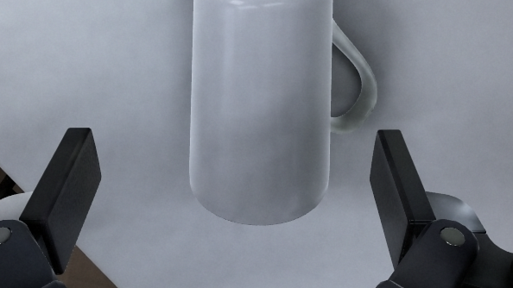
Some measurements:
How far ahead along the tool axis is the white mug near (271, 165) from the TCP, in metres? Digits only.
0.057
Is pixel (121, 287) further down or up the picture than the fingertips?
Down
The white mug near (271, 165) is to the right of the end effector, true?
Yes
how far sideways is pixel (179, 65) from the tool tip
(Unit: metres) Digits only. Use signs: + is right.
-0.043
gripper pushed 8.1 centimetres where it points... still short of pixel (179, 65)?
Yes
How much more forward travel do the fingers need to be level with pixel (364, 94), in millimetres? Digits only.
128
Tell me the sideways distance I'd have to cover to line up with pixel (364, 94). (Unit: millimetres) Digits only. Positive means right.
76
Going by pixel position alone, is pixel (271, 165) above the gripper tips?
No
